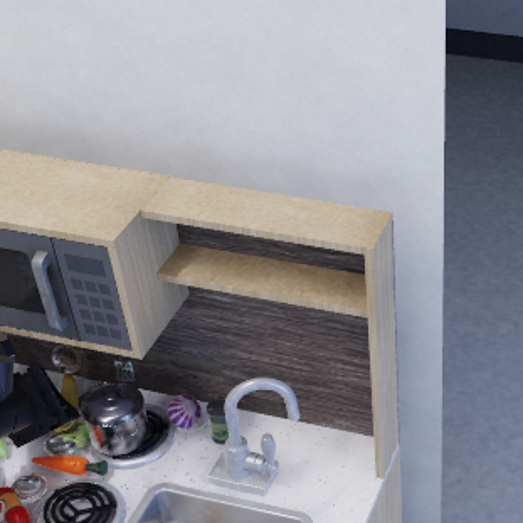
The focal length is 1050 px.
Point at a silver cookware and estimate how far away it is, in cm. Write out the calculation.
Location: (115, 411)
Opposite edges: (82, 404), (140, 404)
Size in the image = 140 − 82 = 58 px
True size ≈ 8.7 cm
Depth = focal length × true size ÷ size in the image = 1050 × 8.7 ÷ 58 = 157.5 cm
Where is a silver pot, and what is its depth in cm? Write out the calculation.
Location: (137, 431)
Opposite edges: (87, 431), (149, 424)
Size in the image = √((149 − 87)² + (431 − 424)²) = 62 px
True size ≈ 9.1 cm
Depth = focal length × true size ÷ size in the image = 1050 × 9.1 ÷ 62 = 154.1 cm
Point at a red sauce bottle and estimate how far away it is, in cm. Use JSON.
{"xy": [7, 498], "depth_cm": 152.2}
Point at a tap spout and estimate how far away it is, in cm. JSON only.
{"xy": [286, 392], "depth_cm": 149.6}
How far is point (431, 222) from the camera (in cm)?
149.2
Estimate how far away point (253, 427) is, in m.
1.67
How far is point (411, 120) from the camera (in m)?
1.40
